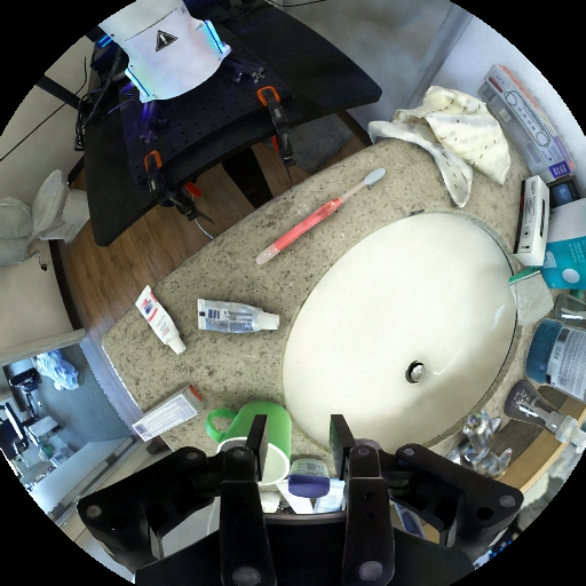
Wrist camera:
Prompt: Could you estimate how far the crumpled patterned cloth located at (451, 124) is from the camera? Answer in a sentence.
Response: The camera depth at the crumpled patterned cloth located at (451, 124) is 176 millimetres.

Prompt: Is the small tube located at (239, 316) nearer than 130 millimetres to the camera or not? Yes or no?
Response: no

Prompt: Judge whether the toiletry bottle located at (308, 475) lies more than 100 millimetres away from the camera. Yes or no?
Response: yes

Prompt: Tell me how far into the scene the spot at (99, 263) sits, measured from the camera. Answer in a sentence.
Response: Seen from the camera, the spot at (99, 263) lies at a depth of 1168 millimetres.

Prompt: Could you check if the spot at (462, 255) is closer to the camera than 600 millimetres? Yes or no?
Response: yes

